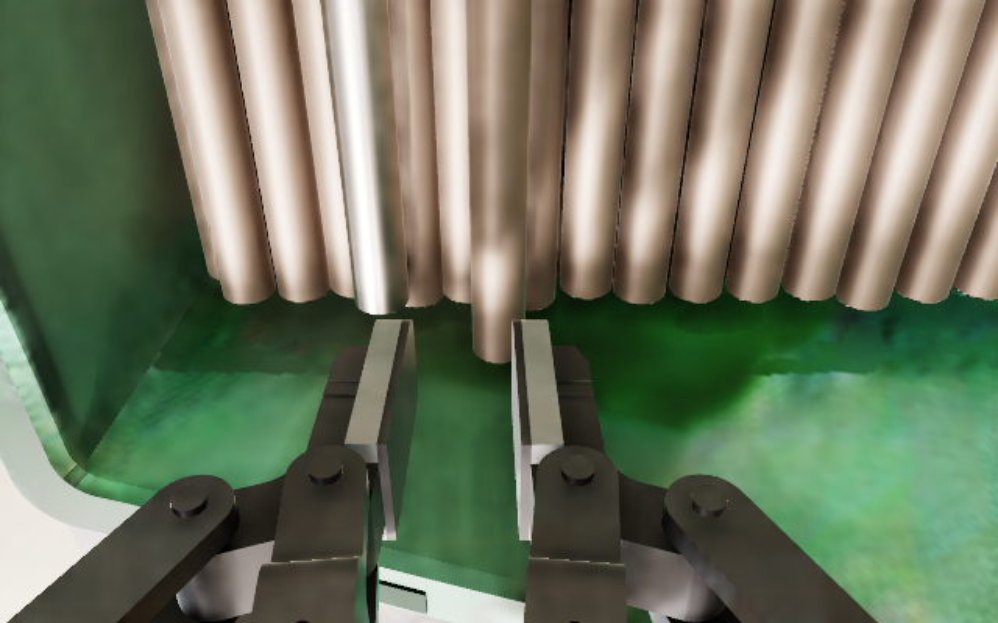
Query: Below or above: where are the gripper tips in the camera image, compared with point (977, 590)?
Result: Above
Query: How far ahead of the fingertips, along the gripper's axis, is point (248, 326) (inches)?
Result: 2.1 inches
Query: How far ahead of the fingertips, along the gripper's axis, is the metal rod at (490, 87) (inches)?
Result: 1.2 inches
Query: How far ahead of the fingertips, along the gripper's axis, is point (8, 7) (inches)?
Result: 1.2 inches
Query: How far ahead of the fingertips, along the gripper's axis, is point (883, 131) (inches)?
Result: 1.7 inches
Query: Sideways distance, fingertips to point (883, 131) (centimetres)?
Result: Right: 8.9 centimetres
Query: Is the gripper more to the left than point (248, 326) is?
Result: No
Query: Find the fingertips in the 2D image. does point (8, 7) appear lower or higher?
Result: Higher
